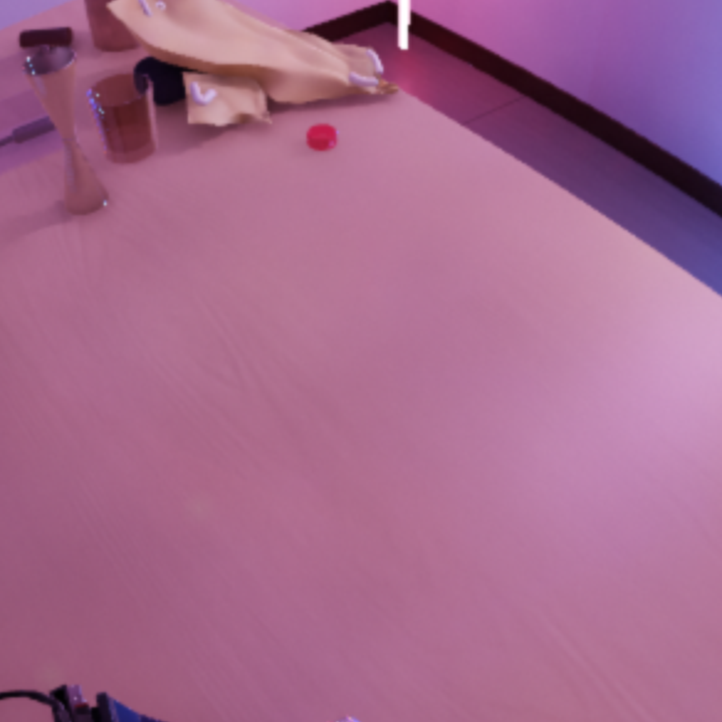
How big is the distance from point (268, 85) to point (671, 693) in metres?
0.703

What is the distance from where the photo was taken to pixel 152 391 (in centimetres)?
60.0

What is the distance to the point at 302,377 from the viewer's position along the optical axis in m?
0.608

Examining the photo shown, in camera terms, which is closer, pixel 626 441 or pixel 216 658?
pixel 216 658

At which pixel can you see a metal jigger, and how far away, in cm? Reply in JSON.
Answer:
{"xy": [48, 90], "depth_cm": 63.4}

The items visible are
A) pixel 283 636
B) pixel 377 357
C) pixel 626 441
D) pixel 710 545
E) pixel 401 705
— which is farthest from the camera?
pixel 377 357

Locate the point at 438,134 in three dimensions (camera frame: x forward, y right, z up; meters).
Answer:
(0.816, 0.080, 0.234)

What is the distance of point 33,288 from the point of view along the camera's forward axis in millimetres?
676

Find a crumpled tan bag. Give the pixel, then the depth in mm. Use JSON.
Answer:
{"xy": [176, 33], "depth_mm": 827}

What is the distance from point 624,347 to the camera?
62.5cm

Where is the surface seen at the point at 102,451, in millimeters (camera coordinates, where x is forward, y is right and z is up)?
(565, -187, -65)

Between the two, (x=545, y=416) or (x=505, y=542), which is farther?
(x=545, y=416)

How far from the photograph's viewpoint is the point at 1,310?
660mm

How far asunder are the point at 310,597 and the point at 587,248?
400 millimetres

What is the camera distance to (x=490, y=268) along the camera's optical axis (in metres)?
0.684

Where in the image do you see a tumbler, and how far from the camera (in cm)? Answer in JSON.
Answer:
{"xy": [119, 95], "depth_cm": 79.0}

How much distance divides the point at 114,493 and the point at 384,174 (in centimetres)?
40.4

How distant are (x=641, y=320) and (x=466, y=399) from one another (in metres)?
0.175

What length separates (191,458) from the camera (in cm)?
56.1

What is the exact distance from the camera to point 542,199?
2.450 feet
